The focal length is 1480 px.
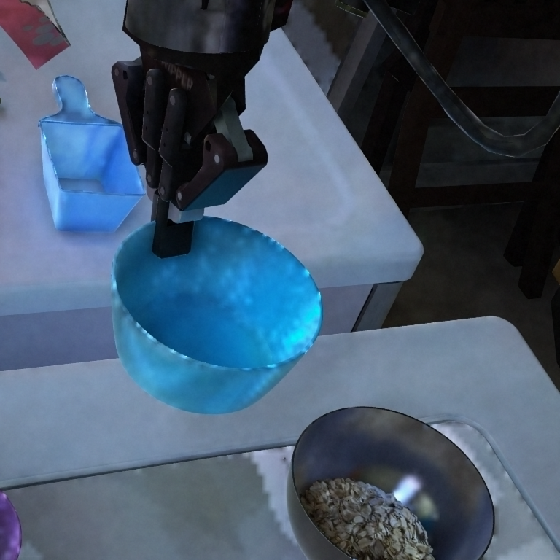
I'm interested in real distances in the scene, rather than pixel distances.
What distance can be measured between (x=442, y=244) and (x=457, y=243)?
1.32 inches

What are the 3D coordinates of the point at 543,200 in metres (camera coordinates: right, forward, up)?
(0.441, 2.471, 0.132)

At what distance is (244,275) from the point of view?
0.851 metres

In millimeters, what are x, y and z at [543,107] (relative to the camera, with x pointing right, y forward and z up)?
(413, 2314, 270)

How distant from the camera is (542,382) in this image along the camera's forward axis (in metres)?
1.026

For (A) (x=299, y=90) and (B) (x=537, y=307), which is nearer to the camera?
(A) (x=299, y=90)

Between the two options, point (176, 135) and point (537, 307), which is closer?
point (176, 135)

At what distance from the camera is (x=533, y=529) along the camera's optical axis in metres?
0.921

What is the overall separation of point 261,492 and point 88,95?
37.7 cm

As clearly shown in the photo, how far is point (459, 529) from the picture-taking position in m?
0.855

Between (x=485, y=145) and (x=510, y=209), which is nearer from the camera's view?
(x=485, y=145)

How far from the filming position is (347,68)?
90.61 inches

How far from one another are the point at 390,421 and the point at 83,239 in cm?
25.4

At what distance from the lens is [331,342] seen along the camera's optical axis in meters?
0.987

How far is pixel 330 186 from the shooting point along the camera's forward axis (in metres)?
1.117

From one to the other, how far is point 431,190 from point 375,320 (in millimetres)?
1218

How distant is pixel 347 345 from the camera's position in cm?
98.9
